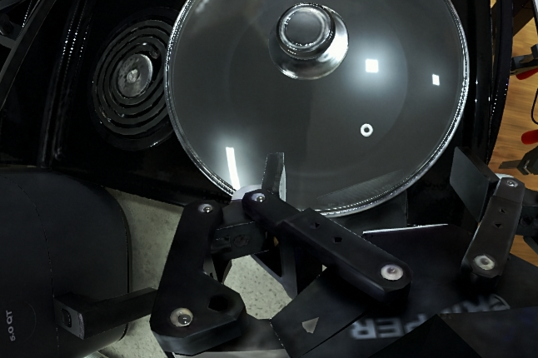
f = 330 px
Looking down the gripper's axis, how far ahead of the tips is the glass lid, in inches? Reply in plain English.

Roughly 3.2in ahead of the tips.

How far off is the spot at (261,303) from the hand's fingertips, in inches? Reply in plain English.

Around 11.7in, I'd say.

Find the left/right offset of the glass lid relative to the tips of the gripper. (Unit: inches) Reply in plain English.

Should be 1.1in to the left.

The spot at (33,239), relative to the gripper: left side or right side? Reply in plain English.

Left, that's it.

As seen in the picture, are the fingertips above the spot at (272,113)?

No.

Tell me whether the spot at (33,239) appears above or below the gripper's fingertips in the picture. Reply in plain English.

In the picture, the spot at (33,239) is below the gripper's fingertips.

